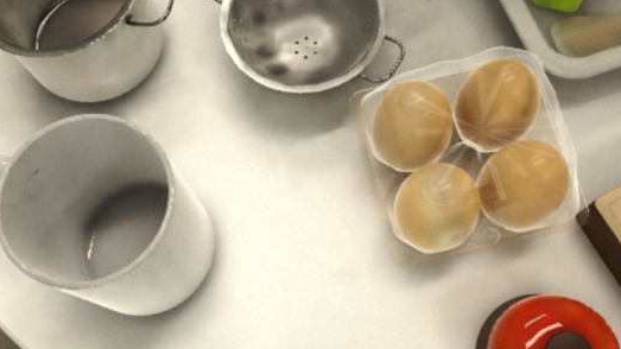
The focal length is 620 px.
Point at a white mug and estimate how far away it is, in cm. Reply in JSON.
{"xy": [74, 213], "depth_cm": 34.5}
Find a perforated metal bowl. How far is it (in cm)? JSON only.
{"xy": [336, 24], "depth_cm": 38.9}
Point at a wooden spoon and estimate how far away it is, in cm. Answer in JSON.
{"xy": [610, 29], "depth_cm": 38.2}
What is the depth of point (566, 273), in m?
0.35
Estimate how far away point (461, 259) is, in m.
0.36
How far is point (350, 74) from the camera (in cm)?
34.5
